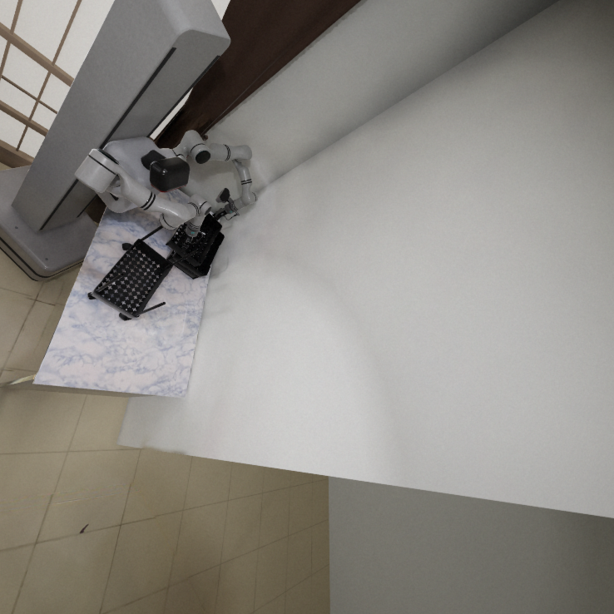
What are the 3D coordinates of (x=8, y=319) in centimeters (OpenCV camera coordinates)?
(-162.4, 6.9, 148.8)

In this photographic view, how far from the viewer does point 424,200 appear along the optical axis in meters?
1.010

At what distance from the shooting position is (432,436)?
753mm

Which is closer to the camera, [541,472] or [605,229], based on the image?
[541,472]

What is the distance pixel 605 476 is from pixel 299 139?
1631mm

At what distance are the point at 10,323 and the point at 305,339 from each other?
5.427 feet

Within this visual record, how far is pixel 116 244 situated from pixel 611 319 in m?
1.801

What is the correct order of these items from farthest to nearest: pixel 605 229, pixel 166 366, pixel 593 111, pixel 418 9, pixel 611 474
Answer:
pixel 166 366
pixel 418 9
pixel 593 111
pixel 605 229
pixel 611 474

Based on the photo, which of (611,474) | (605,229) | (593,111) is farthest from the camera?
(593,111)

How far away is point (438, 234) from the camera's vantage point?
93.4 centimetres

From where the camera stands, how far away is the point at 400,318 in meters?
0.916

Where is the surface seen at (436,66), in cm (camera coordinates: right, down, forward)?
(53.8, -100.1, 113.8)

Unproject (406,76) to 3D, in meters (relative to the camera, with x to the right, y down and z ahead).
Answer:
(0.426, -0.989, 1.171)

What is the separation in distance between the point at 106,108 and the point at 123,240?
0.666 metres

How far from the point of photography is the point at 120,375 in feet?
4.078

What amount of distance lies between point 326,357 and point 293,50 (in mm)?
1182

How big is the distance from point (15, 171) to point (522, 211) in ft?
7.422

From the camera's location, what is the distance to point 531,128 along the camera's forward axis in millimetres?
868

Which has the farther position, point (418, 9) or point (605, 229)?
point (418, 9)

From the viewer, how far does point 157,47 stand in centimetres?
69.8

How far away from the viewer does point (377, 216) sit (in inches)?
44.00

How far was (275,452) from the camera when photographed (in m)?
1.031

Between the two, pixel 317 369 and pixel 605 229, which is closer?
pixel 605 229
